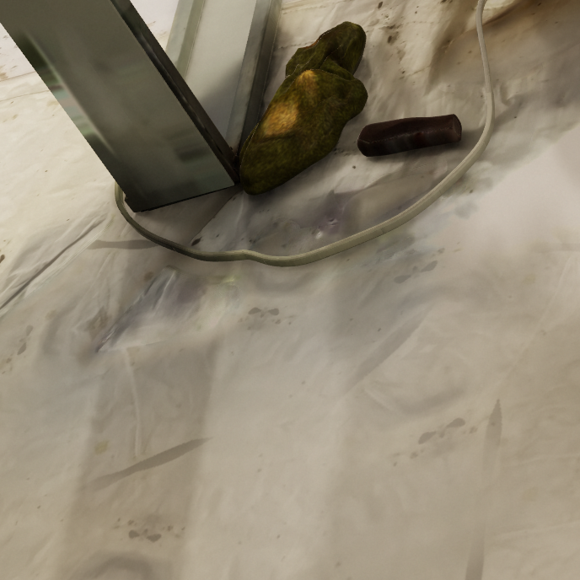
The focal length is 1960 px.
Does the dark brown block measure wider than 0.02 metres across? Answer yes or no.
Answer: yes
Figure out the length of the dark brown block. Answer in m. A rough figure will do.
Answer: 0.1
